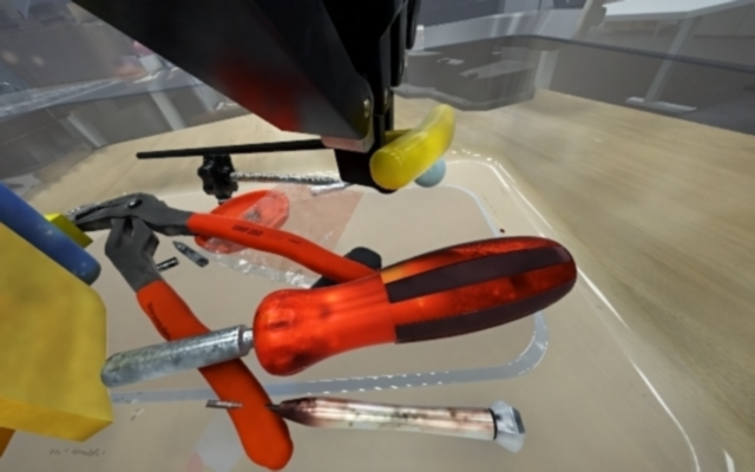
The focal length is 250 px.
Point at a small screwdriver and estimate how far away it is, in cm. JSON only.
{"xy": [467, 419], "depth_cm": 7.0}
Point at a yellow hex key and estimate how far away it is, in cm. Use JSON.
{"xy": [422, 151], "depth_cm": 7.6}
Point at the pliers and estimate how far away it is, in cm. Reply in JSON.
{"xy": [135, 257], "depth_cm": 13.7}
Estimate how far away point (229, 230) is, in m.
0.138
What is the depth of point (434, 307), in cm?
7.8
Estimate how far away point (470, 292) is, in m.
0.079
